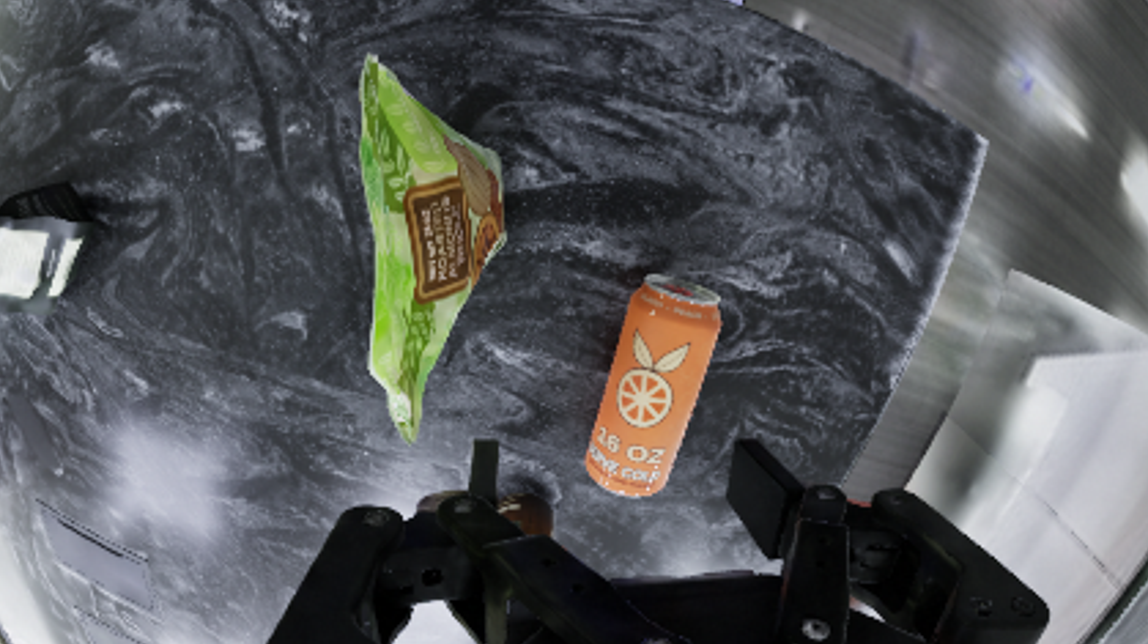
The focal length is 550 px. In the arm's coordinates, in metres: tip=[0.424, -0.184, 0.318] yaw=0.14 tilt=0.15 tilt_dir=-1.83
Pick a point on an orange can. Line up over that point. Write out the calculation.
Orange can: pixel (667, 363)
Where the gripper would land: (578, 271)
Gap right in the picture ≈ 0.057 m
Gap up in the picture ≈ -0.042 m
Picture right, in the arm's axes = (cos(yaw), sin(yaw)) = (cos(0.14), sin(0.14)) = (0.990, 0.140)
Picture up, in the arm's axes = (-sin(yaw), cos(yaw)) = (-0.140, 0.990)
Move = gap right × picture right + gap up × picture up = 0.057 × (0.990, 0.140) + (-0.042) × (-0.140, 0.990) = (0.062, -0.034) m
New position = tip + move = (0.424, -0.184) + (0.062, -0.034) = (0.486, -0.218) m
Length of the move = √(0.062² + (-0.034)²) = 0.071 m
Lined up before moving (within 0.02 m)? 0.071 ≥ 0.02, so no
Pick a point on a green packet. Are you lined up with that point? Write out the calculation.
Green packet: pixel (437, 215)
Where the gripper would land: (578, 271)
Gap right in the picture ≈ -0.079 m
Gap up in the picture ≈ 0.057 m
Picture right, in the arm's axes = (cos(yaw), sin(yaw)) = (cos(0.14), sin(0.14)) = (0.990, 0.140)
Picture up, in the arm's axes = (-sin(yaw), cos(yaw)) = (-0.140, 0.990)
Move = gap right × picture right + gap up × picture up = -0.079 × (0.990, 0.140) + 0.057 × (-0.140, 0.990) = (-0.086, 0.045) m
New position = tip + move = (0.424, -0.184) + (-0.086, 0.045) = (0.338, -0.139) m
Length of the move = √((-0.086)² + 0.045²) = 0.097 m
Lined up (within 0.02 m)? 0.097 ≥ 0.02, so no
